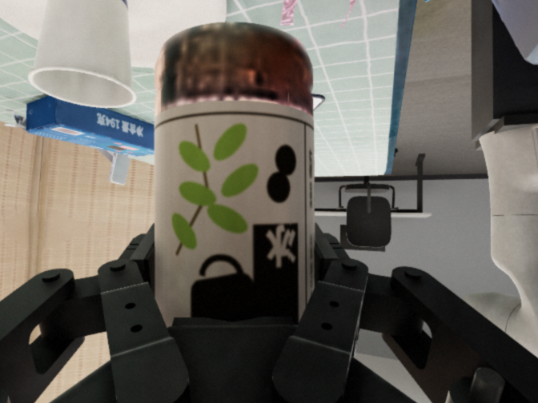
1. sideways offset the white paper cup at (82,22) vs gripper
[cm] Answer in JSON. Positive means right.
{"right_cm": -10.0}
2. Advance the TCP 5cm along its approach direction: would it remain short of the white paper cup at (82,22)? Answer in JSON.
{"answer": true}
